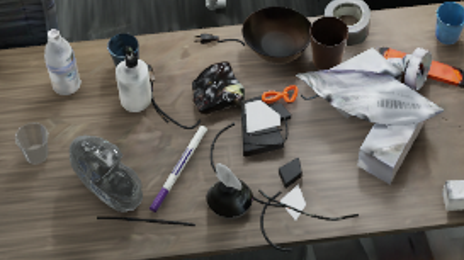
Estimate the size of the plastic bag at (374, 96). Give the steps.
True span ≈ 31.1 cm
Edges: (302, 73), (433, 116)
Apparent span = √((433 - 302)² + (116 - 73)²) = 138 px
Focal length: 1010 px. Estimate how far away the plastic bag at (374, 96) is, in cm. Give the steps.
Depth = focal length · true span / apparent span = 1010 · 31.1 / 138 = 227.6 cm
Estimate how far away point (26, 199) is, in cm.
222.8
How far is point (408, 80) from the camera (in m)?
2.35
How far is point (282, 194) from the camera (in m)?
2.24
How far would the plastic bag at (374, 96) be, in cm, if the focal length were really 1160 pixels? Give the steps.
Depth = focal length · true span / apparent span = 1160 · 31.1 / 138 = 261.4 cm
